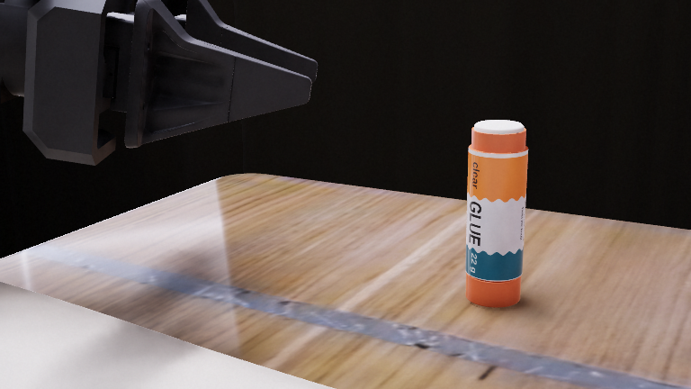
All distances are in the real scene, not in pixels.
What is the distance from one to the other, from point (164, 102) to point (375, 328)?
0.141 metres

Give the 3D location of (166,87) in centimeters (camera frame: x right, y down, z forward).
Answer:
(-7.5, -4.5, 32.8)

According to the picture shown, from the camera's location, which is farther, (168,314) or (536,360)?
(168,314)

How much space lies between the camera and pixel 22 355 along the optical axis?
12.37 inches

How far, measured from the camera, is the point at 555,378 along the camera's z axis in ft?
1.048

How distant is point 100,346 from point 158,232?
192mm

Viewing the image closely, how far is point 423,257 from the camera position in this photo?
0.456 meters

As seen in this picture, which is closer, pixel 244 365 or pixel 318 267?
pixel 244 365

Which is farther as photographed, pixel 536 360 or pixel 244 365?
pixel 536 360

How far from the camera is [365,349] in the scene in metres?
0.346

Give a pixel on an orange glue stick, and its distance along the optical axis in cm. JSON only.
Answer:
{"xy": [484, 267], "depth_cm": 38.1}

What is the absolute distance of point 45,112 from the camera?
28.0cm

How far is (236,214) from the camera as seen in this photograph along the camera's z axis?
1.782ft

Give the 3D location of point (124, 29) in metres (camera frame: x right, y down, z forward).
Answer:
(-0.085, -0.063, 0.301)

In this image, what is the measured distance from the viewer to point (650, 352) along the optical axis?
34.0 cm

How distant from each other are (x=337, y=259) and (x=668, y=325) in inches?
7.11

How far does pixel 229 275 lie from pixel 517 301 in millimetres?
157

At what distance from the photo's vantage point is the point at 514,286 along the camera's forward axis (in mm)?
385
